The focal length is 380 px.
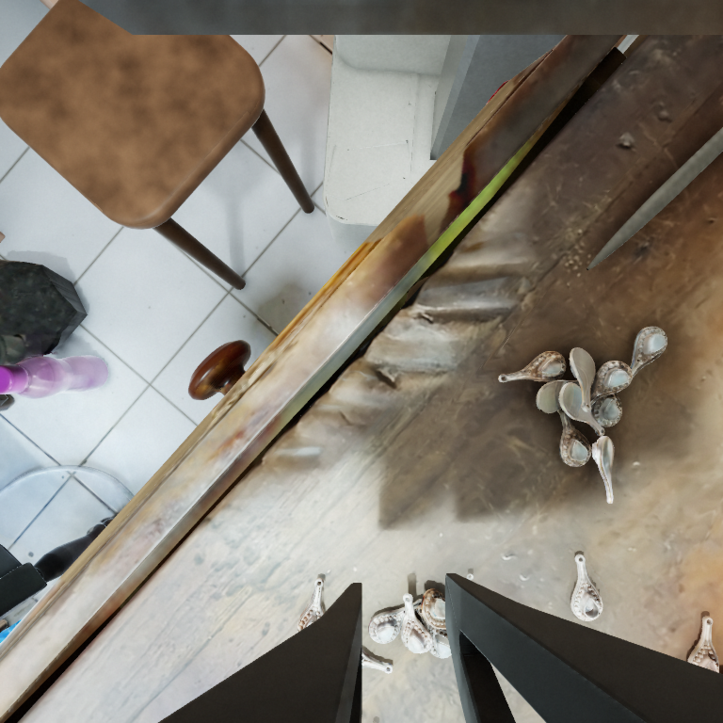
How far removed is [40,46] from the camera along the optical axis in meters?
0.498

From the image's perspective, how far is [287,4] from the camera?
14 millimetres

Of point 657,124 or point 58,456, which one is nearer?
point 657,124

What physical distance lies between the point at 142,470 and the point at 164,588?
95.8 cm

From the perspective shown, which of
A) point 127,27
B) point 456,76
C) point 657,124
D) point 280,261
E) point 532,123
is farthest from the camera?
point 280,261

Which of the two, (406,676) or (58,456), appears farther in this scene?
(58,456)

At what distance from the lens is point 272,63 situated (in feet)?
3.032

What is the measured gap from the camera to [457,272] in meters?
0.137

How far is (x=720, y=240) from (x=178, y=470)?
0.234 m

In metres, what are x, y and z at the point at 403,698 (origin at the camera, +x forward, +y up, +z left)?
(0.134, -0.119, -0.015)

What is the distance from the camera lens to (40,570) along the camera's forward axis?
0.704 metres

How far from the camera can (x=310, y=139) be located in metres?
0.927

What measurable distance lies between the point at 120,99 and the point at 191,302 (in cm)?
49.2

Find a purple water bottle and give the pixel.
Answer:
(67, 373)

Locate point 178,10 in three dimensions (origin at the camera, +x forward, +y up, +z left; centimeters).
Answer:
(1.5, 1.4, 0.7)

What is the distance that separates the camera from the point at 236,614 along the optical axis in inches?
5.29

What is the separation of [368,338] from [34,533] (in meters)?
1.131

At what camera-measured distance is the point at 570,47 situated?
171 mm
